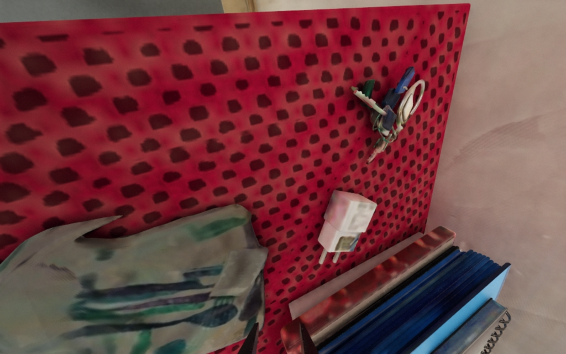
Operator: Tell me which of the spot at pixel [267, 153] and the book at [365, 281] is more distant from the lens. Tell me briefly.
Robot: The book at [365, 281] lies farther out.
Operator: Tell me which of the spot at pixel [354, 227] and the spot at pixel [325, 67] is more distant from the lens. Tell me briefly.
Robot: The spot at pixel [354, 227] lies farther out.
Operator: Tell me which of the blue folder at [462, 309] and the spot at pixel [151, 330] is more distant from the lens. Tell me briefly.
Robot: The blue folder at [462, 309] lies farther out.
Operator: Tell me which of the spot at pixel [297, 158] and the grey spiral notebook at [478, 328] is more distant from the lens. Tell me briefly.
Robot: The grey spiral notebook at [478, 328] lies farther out.
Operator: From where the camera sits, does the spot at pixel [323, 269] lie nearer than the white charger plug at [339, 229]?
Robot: No
